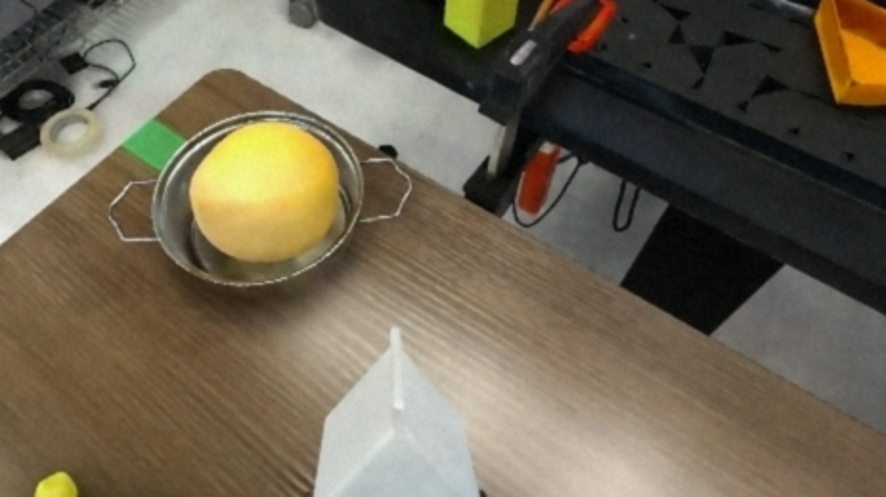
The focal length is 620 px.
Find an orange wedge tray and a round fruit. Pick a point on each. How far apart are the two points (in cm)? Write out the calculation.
Orange wedge tray: pixel (881, 58), depth ≈ 32.1 cm
Round fruit: pixel (295, 203), depth ≈ 26.1 cm
Offset in the image plane ≈ 30.4 cm
Depth offset = 32.1 - 26.1 = 6.0 cm
Straight-line distance = sqrt(offset in the image plane^2 + depth offset^2) = sqrt(30.4^2 + 6.0^2) = 31.0 cm
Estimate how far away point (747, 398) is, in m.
0.266
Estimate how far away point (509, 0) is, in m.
0.341
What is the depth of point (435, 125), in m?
1.263
